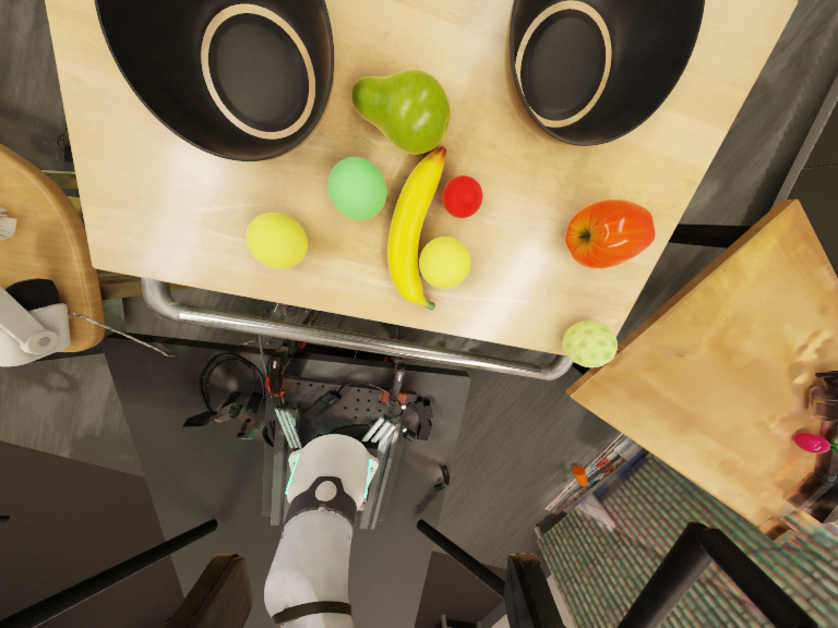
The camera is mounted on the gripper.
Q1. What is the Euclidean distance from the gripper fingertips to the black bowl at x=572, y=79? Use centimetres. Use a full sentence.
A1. From the end effector fingertips to the black bowl at x=572, y=79 it is 41.8 cm.

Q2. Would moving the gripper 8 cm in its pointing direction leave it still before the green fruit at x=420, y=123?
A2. yep

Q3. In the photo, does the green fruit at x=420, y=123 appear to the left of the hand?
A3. nope

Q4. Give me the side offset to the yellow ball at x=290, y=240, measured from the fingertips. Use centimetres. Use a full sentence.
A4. Compared with the fingertips, the yellow ball at x=290, y=240 sits off to the side by 12.1 cm to the left.

